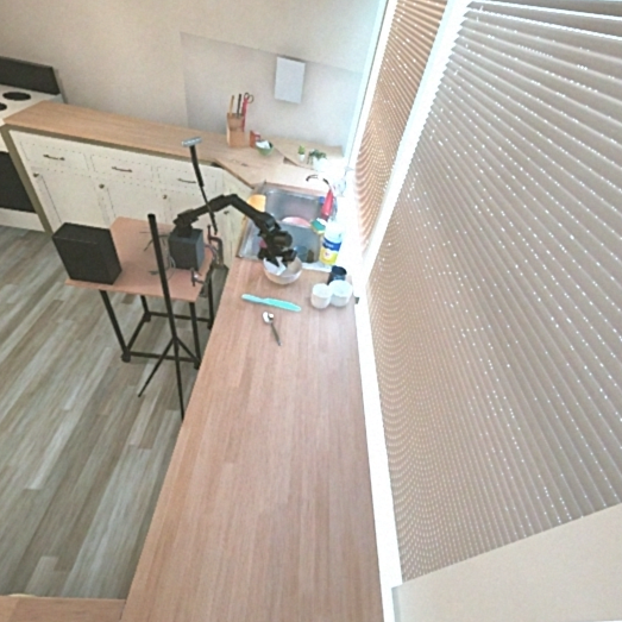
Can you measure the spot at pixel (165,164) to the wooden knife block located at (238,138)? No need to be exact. 2 feet
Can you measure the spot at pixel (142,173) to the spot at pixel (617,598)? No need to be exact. 10 feet
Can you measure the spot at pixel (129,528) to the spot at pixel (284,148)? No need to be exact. 9 feet
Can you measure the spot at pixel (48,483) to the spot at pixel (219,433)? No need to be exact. 4 feet
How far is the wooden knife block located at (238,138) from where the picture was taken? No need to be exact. 9 feet
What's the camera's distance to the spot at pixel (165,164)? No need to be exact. 8 feet
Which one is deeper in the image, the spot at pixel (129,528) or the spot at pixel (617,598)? The spot at pixel (129,528)
